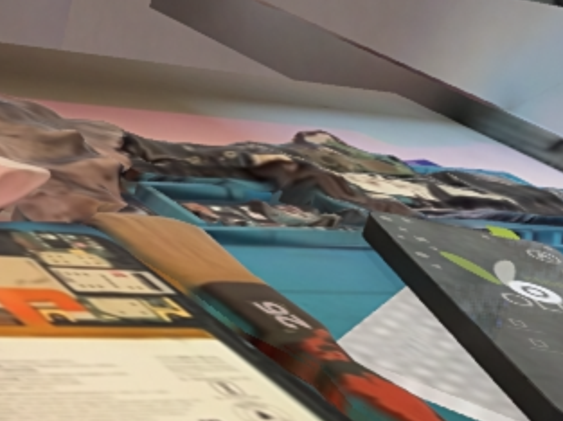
Checking: how far is the black phone @ [517, 385] from my camera right now in inches? No need to be exact. Use a full sentence.
Answer:
From where the picture was taken, the black phone @ [517, 385] is about 15 inches away.
The white bubble wrap sheet @ [441, 362] to the black phone @ [517, 385], how far in inches? No need to be exact. Use a full sentence.
Answer:
The estimated distance from the black phone @ [517, 385] to the white bubble wrap sheet @ [441, 362] is 1 inch.
Would you say the white bubble wrap sheet @ [441, 362] or the surface at [169, 403] is farther from the camera? Use a full sentence.
Answer:
Between the white bubble wrap sheet @ [441, 362] and the surface at [169, 403], the greater distance from the camera belongs to the white bubble wrap sheet @ [441, 362].
